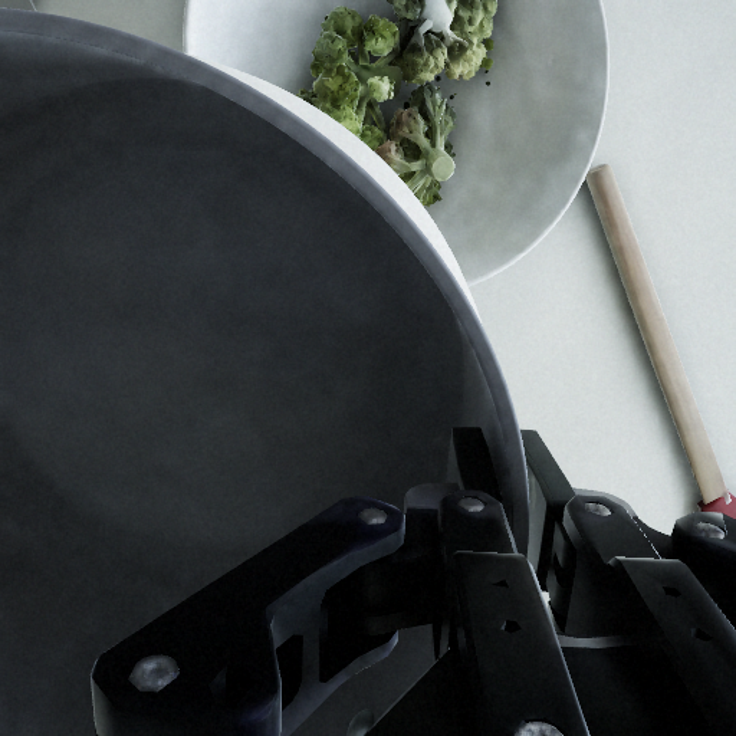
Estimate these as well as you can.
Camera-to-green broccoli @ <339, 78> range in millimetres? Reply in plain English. About 277 millimeters.
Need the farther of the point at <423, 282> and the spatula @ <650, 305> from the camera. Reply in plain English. The spatula @ <650, 305> lies farther out.
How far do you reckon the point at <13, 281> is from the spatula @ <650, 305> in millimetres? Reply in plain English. Around 310 millimeters.
